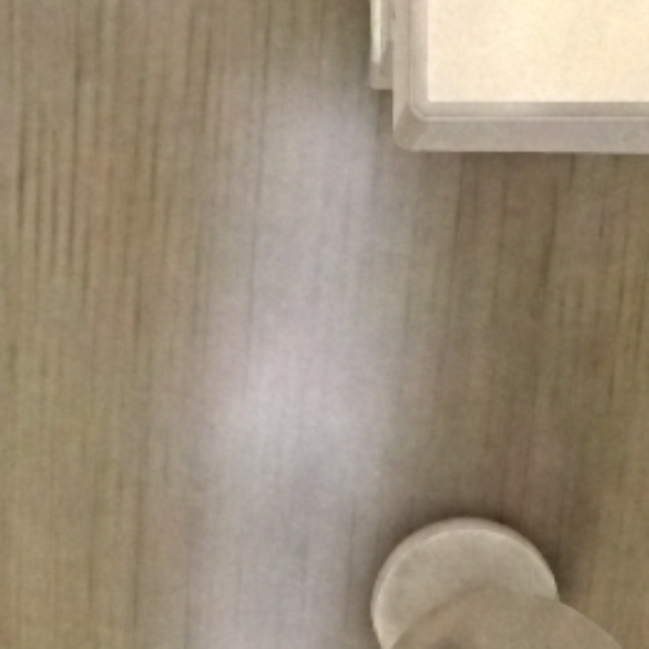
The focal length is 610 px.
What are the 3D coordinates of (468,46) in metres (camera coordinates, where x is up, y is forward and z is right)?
(0.019, 0.040, 0.010)

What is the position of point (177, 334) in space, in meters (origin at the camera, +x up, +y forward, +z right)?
(-0.002, 0.133, -0.032)

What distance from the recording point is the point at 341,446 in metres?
0.135

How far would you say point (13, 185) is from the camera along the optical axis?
0.428ft

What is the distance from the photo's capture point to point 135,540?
0.140 m

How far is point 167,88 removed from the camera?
5.00 inches

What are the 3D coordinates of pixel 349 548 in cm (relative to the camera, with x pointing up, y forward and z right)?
(-5.1, 13.8, 0.6)

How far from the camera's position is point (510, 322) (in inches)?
5.14

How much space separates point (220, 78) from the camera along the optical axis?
0.414 ft

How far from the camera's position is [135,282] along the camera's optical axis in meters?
0.132

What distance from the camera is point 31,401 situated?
0.136 meters

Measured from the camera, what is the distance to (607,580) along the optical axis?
0.450ft
